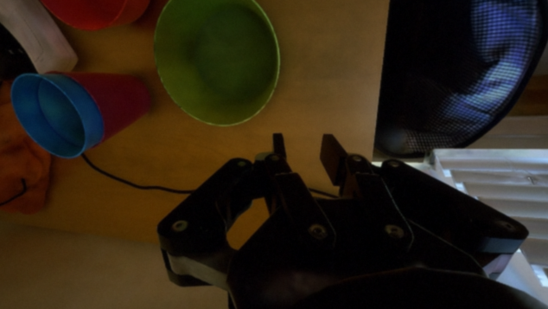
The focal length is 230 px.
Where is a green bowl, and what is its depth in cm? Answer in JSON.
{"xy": [225, 56], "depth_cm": 24.2}
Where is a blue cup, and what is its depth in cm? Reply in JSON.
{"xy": [73, 120], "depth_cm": 24.8}
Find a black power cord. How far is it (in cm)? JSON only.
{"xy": [22, 180], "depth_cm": 35.5}
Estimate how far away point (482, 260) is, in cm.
8.0
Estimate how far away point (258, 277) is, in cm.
6.6
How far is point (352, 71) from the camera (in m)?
0.222
